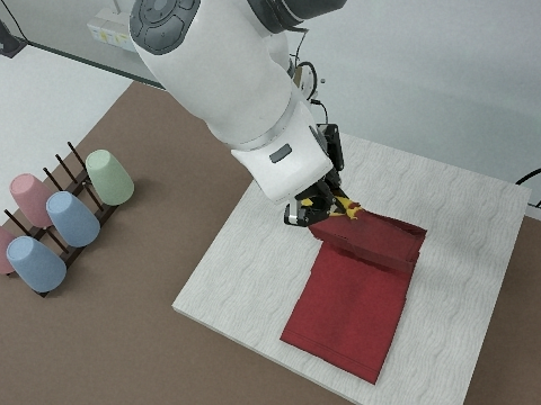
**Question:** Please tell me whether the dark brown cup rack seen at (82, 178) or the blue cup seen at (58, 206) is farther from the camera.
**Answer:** dark brown cup rack

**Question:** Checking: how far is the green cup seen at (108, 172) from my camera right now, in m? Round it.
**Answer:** 0.98

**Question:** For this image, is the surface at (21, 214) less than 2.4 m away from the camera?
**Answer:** Yep.

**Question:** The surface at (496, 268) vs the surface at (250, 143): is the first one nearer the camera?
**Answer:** Nope.

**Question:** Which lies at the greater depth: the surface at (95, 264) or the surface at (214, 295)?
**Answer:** surface at (95, 264)

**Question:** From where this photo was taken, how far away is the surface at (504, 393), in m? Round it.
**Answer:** 0.80

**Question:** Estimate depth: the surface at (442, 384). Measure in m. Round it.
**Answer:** 0.71

